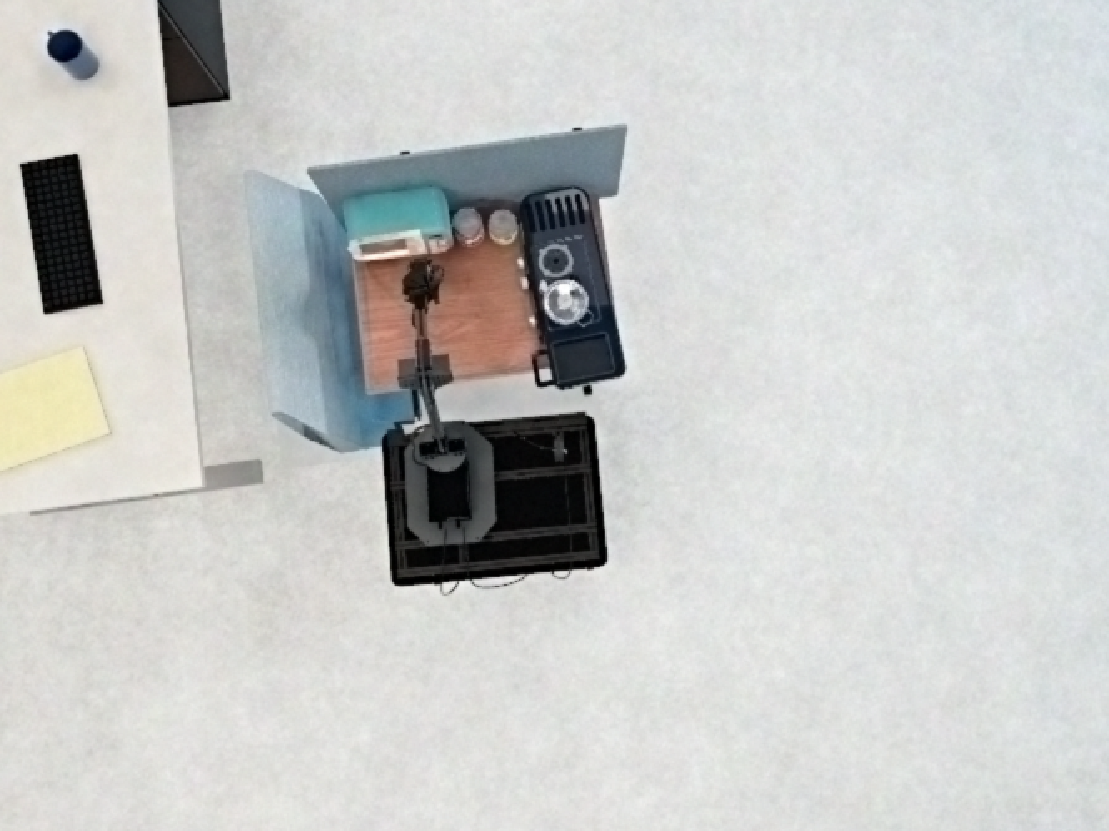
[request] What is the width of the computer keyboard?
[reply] About 0.13 meters
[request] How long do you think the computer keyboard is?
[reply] About 0.36 meters
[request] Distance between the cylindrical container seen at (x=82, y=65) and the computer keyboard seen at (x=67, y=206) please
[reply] About 0.32 meters
